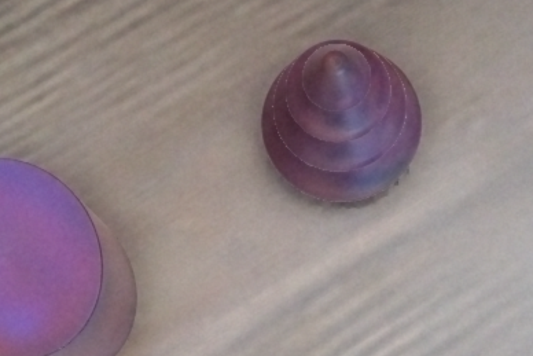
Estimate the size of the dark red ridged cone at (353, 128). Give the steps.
True size ~ 3.5 cm
Opposite edges: (270, 87), (413, 159)
Apparent size = sqrt((413 - 270)**2 + (159 - 87)**2) = 160 px
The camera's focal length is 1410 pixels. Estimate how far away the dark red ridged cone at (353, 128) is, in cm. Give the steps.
Depth = focal length * true size / apparent size = 1410 * 3.5 / 160 = 30.8 cm
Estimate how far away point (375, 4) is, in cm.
31.9
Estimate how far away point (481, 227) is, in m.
0.307
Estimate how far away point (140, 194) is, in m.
0.313
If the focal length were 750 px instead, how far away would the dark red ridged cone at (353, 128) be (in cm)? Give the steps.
Depth = focal length * true size / apparent size = 750 * 3.5 / 160 = 16.4 cm
